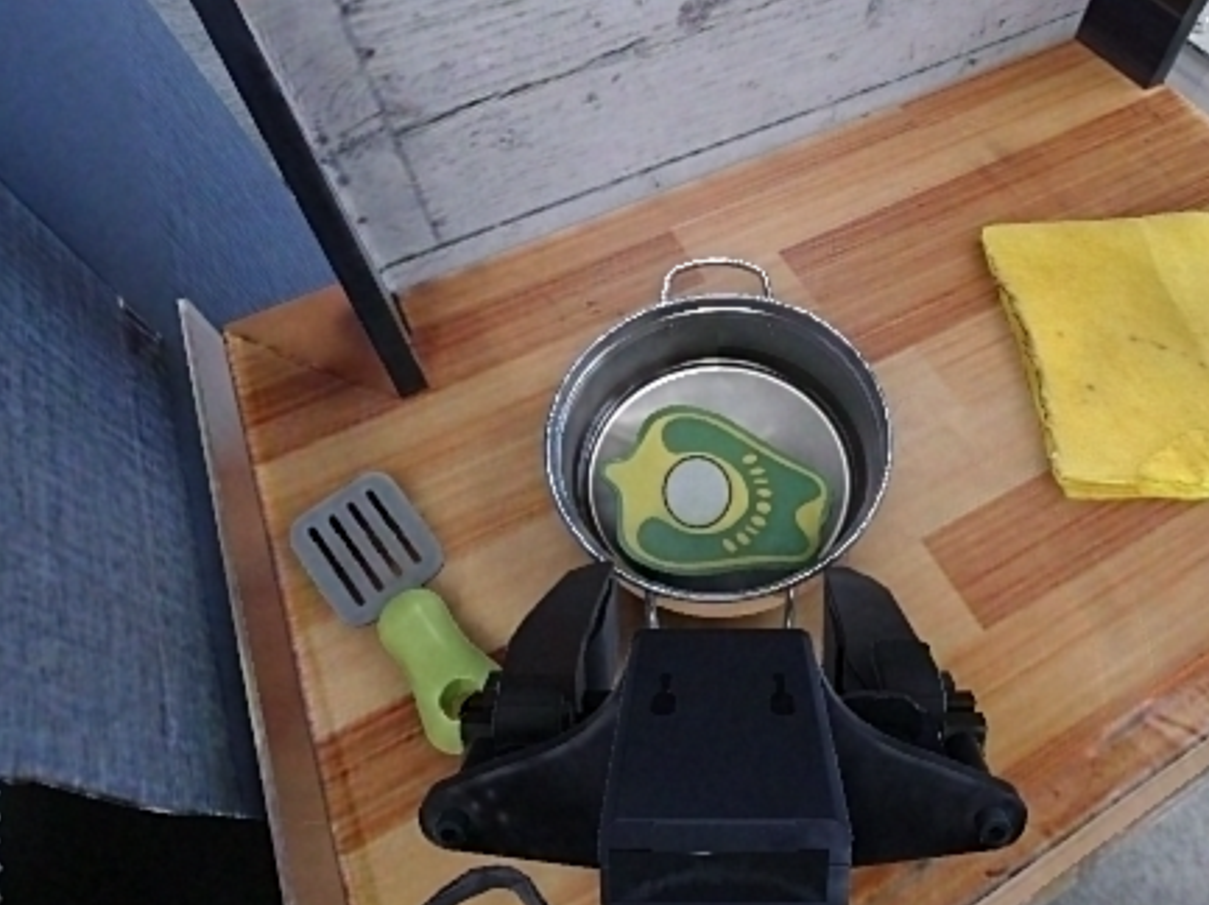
- the green block real width: 63 millimeters.
- estimated 3D distance, the green block at (699,493) to the yellow towel at (1151,395): 156 millimeters.
- camera depth of the yellow towel: 262 millimeters.
